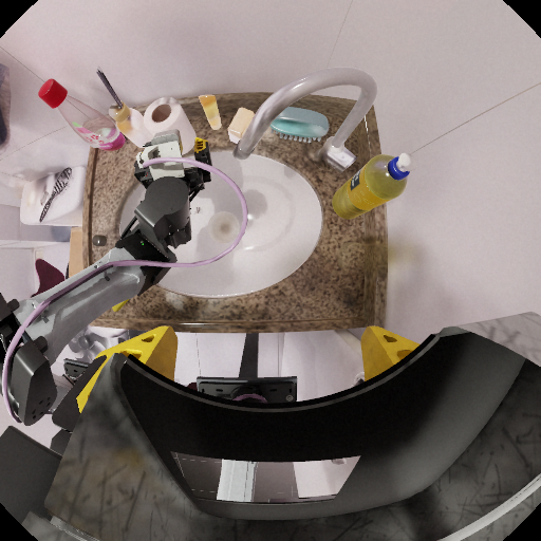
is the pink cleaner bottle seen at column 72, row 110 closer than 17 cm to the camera No
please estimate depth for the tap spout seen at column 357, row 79 16.9 cm
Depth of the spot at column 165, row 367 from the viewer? 10.0 cm
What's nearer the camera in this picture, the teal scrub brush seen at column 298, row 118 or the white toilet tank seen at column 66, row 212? The teal scrub brush
